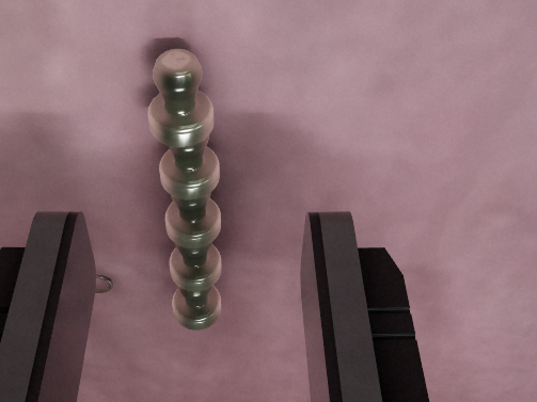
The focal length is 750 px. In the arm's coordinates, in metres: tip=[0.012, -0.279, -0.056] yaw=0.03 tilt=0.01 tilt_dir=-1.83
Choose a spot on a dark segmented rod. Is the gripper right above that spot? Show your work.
Dark segmented rod: pixel (190, 130)
Going straight down, the gripper lands at: (200, 153)
Error right in the picture ≈ -0.001 m
Error up in the picture ≈ 0.011 m
Picture right, in the arm's axes = (cos(yaw), sin(yaw)) = (cos(0.03), sin(0.03)) = (1.000, 0.030)
Picture up, in the arm's axes = (-sin(yaw), cos(yaw)) = (-0.030, 1.000)
Move = error right * picture right + error up * picture up = -0.001 * (1.000, 0.030) + 0.011 * (-0.030, 1.000) = (-0.001, 0.011) m
New position = tip + move = (0.012, -0.279) + (-0.001, 0.011) = (0.011, -0.268) m
Distance to move = sqrt((-0.001)^2 + 0.011^2) = 0.011 m
Lined up (within 0.02 m)? 0.011 < 0.02, so yes
